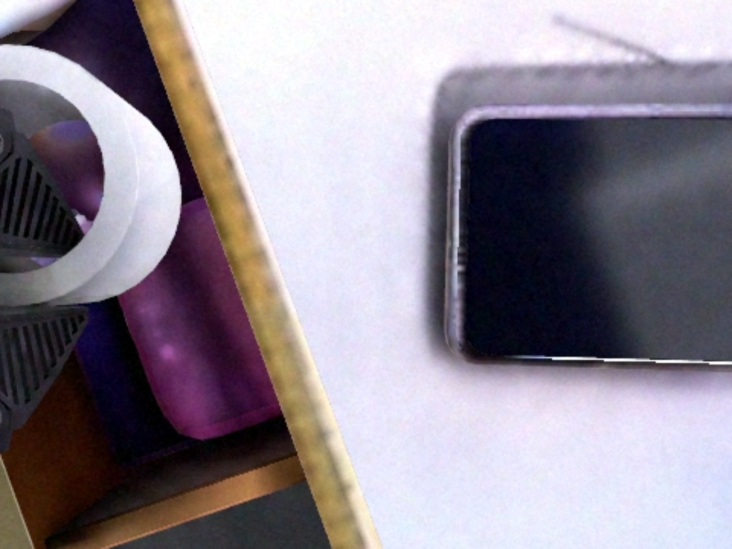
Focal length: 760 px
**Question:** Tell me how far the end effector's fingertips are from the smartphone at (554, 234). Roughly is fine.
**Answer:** Estimated at 0.14 metres.

